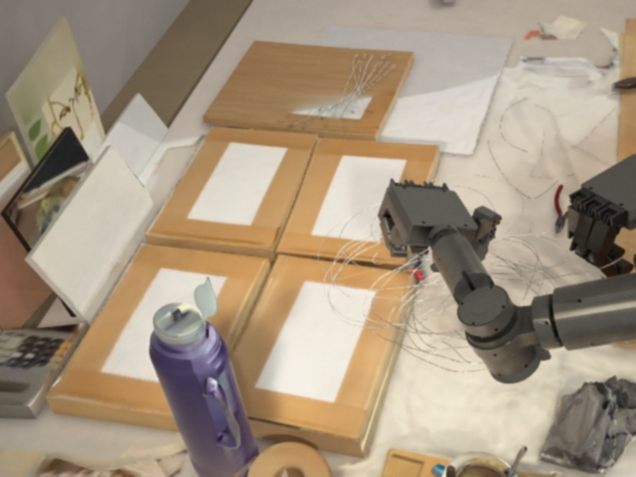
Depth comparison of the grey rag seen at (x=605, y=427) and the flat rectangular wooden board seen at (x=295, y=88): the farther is the flat rectangular wooden board.
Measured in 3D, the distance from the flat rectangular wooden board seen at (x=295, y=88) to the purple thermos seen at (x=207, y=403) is one hundred one centimetres.
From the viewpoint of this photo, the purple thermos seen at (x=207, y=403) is one hundred eight centimetres away.
